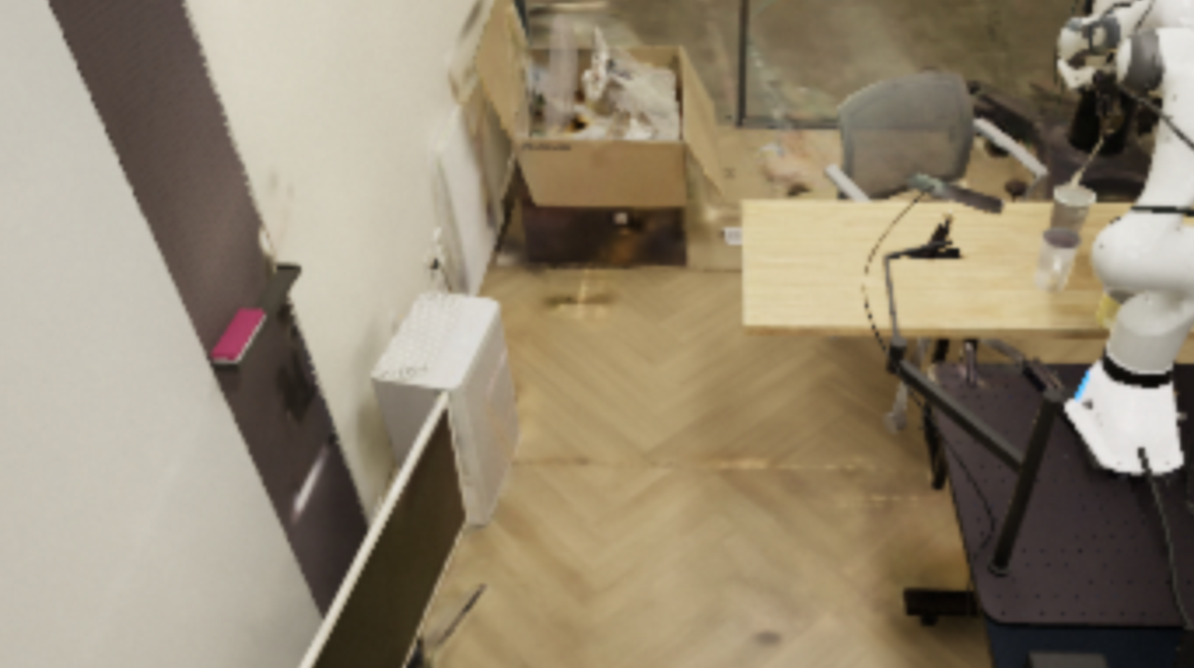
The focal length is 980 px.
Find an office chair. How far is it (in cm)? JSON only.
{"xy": [912, 141], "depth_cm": 281.3}
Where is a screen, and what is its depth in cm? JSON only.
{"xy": [383, 624], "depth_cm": 201.2}
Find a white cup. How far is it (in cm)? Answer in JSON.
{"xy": [1052, 253], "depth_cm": 215.7}
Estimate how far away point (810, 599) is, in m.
2.413
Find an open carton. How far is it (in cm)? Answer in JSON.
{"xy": [642, 103], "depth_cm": 327.4}
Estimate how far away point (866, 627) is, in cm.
235.0
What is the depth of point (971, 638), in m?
2.324
